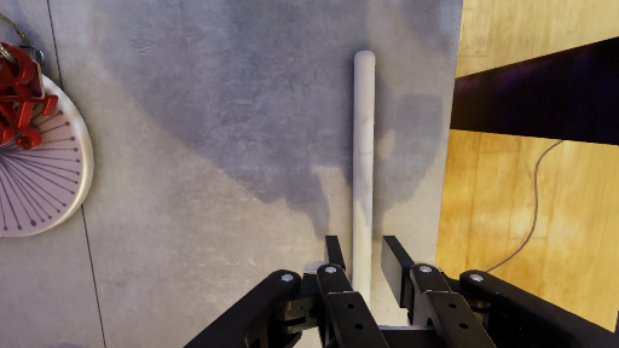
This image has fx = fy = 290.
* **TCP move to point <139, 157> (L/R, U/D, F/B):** Left 13.0 cm, up 5.3 cm and forward 1.3 cm.
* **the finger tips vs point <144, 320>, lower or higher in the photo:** Higher.
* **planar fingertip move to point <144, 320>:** Left 14.0 cm and down 5.8 cm.
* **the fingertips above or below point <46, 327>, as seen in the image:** Above.
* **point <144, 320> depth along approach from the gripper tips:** 1.5 cm.
